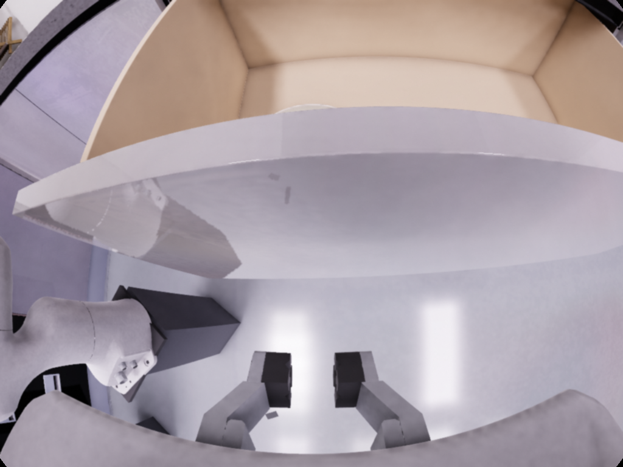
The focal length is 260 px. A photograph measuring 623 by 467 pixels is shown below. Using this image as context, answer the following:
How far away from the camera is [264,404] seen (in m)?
0.082

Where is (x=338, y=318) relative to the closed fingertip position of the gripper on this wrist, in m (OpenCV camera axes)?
(0.084, 0.214, 0.693)

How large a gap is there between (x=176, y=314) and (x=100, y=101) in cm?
49.6

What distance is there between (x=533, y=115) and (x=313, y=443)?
1.088 metres

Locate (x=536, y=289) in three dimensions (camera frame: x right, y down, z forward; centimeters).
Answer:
(82.8, 20.5, 71.3)

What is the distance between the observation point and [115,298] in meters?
0.459

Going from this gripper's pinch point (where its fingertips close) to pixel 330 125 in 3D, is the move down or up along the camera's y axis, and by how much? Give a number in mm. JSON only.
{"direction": "up", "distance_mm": 84}

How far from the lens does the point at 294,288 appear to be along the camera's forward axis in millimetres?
837

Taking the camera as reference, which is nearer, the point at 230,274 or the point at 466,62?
the point at 230,274

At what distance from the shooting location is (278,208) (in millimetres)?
109

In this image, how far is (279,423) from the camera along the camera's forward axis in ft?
2.353

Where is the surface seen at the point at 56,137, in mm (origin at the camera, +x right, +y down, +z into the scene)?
(-641, -243, 414)

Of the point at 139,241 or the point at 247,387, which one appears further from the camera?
the point at 139,241

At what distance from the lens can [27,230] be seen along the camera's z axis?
53.4 centimetres

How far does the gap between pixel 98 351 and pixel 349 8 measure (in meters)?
0.718

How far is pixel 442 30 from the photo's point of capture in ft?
1.165

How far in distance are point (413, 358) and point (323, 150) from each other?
0.840m

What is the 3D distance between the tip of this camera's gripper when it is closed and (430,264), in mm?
214

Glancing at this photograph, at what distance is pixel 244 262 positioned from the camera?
0.799 feet

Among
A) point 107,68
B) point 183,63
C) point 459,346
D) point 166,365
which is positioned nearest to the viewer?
point 183,63

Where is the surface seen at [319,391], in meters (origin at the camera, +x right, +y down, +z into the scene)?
(0.026, 0.502, 0.736)

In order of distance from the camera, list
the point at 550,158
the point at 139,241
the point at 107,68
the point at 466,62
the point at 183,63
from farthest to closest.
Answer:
the point at 466,62 > the point at 107,68 > the point at 183,63 > the point at 139,241 > the point at 550,158

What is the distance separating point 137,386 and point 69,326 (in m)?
0.232

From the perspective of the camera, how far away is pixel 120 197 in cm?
9.0

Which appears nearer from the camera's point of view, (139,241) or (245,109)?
(139,241)

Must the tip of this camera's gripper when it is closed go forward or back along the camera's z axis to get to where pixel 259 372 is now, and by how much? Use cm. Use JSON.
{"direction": "back", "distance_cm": 1.7}

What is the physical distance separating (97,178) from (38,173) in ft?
3.208
